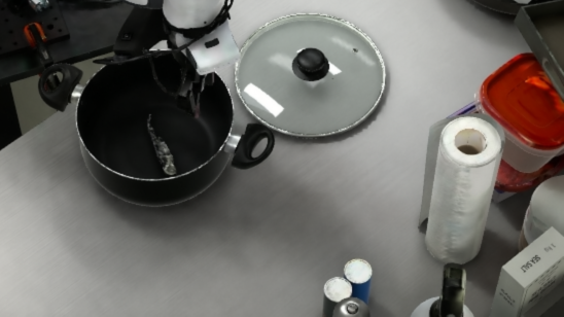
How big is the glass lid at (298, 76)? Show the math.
True span: about 24.6 cm
Edge pixels: (233, 76), (385, 76)
Span in the image = 385 - 233 = 152 px
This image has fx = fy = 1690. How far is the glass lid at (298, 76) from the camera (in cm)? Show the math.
Depth = focal length * true span / span in the image = 1690 * 24.6 / 152 = 273.5 cm
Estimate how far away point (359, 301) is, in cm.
227.7
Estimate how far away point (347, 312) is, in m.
2.264
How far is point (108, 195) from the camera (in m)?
2.624
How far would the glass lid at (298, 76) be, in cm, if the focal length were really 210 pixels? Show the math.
Depth = focal length * true span / span in the image = 210 * 24.6 / 152 = 34.0 cm
